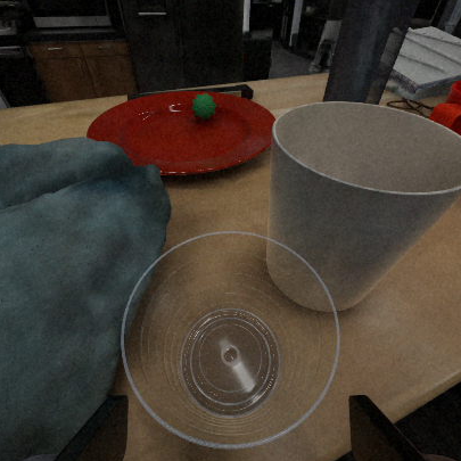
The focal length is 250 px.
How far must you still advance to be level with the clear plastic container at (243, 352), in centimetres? 5.0 cm
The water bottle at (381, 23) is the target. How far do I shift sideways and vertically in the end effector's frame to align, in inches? right by 7.6 in, up by 14.2 in
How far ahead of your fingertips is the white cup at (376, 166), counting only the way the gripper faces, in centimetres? 5.3 cm
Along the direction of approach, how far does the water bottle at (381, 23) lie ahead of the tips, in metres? 0.177 m
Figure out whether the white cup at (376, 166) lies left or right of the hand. right
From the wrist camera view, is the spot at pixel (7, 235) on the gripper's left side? yes
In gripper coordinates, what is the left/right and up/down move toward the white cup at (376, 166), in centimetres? right by 10.0 cm, up by 12.4 cm
